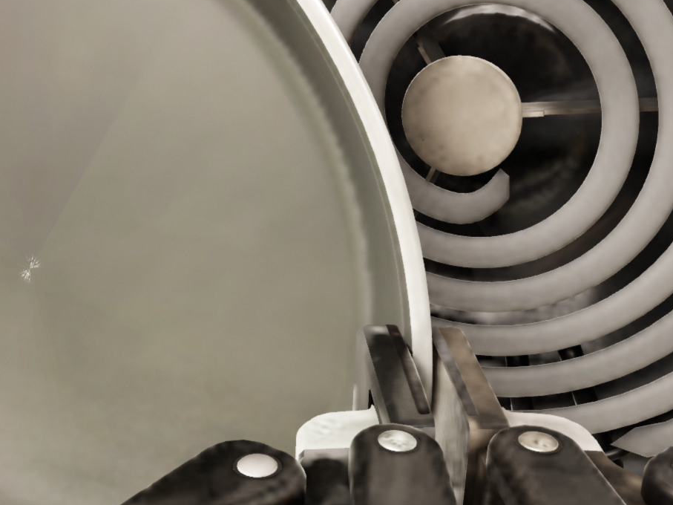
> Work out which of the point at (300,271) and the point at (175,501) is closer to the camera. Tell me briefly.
The point at (175,501), I think.
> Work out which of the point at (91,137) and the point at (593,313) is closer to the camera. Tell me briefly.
The point at (91,137), I think.
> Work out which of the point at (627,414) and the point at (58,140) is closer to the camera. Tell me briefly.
The point at (58,140), I think.
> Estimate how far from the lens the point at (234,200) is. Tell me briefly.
Depth: 7.8 inches.
